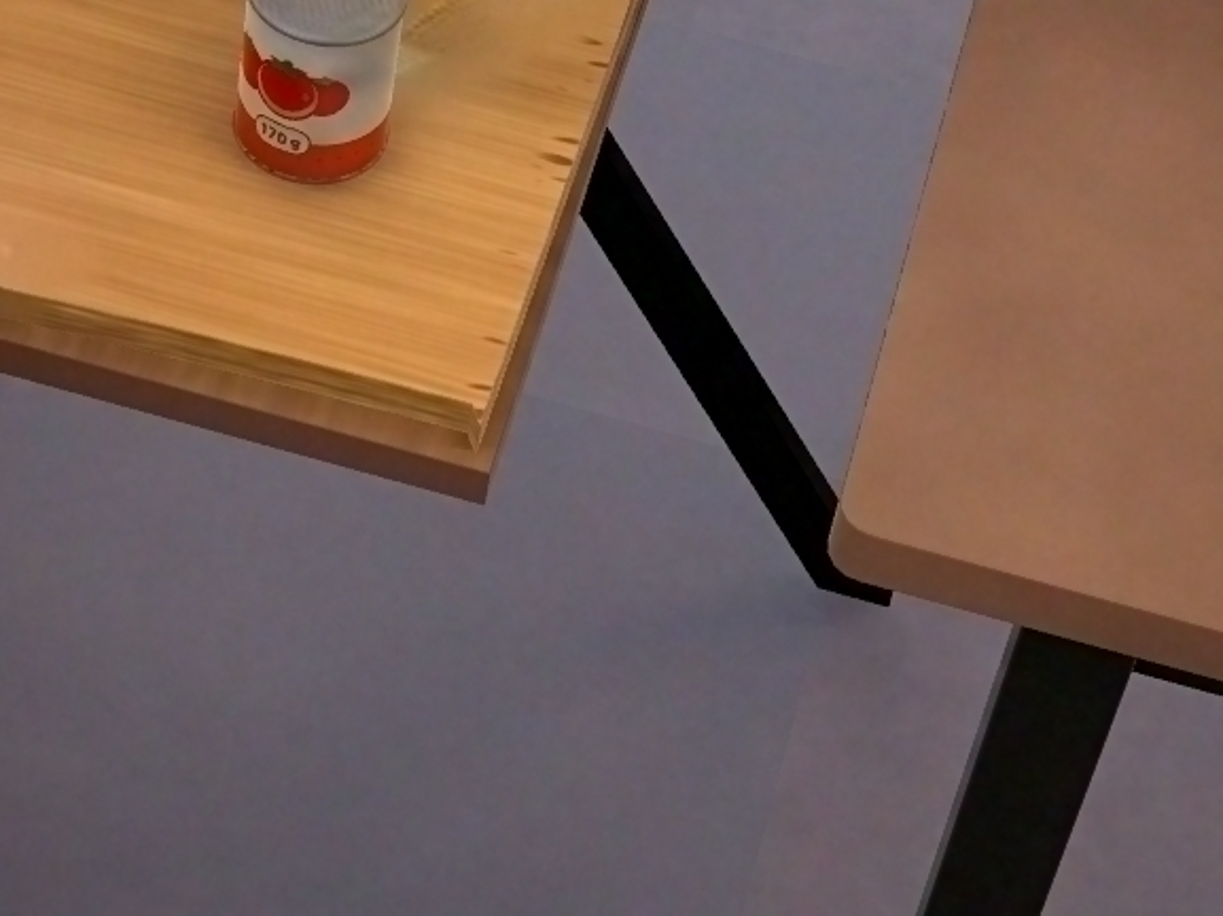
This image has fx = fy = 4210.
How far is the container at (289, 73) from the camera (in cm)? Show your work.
Actual span ≈ 4.4 cm
Edge pixels: (241, 50), (396, 65)
Span in the image = sqrt((396 - 241)^2 + (65 - 50)^2) = 156 px
Distance from the camera = focal length * actual span / span in the image = 4210 * 4.4 / 156 = 118.7 cm
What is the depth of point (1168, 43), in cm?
136.0
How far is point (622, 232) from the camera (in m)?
1.98
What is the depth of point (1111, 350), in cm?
126.4
